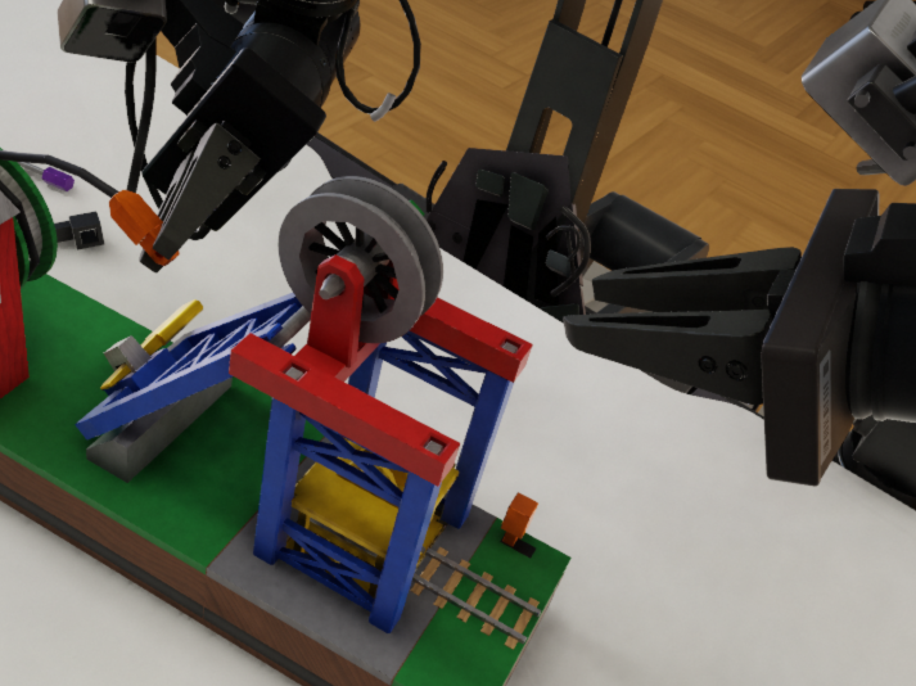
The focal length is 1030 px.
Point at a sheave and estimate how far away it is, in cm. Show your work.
Pixel: (420, 285)
Edge pixels: (302, 200), (419, 317)
Size in pixels = sqrt((419 - 302)^2 + (317 - 200)^2) = 165 px
Actual size: about 6.5 cm
Distance = focal length * actual size / size in pixels = 1030 * 6.5 / 165 = 40.6 cm
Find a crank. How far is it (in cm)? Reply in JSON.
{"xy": [63, 229], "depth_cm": 71.3}
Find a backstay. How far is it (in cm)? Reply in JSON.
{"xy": [193, 359], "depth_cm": 52.8}
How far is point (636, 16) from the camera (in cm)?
69.8
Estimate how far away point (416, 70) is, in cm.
55.3
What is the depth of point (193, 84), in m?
0.513
